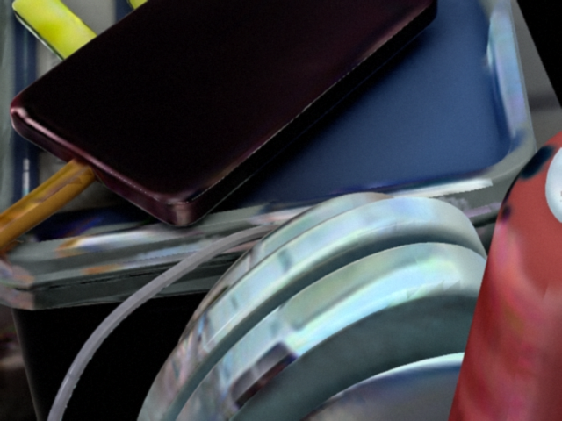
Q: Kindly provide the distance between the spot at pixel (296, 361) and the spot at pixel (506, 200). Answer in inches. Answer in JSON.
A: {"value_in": 4.8}
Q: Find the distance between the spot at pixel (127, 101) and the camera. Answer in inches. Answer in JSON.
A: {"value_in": 22.8}
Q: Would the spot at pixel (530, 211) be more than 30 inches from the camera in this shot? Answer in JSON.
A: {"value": false}
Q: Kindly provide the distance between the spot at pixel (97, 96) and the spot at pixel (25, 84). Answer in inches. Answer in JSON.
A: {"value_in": 2.0}
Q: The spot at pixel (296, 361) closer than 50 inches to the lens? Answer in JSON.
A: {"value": true}
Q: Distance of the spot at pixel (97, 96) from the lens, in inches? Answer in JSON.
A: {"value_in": 22.9}
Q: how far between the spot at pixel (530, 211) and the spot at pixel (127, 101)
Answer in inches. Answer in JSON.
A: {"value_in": 9.1}
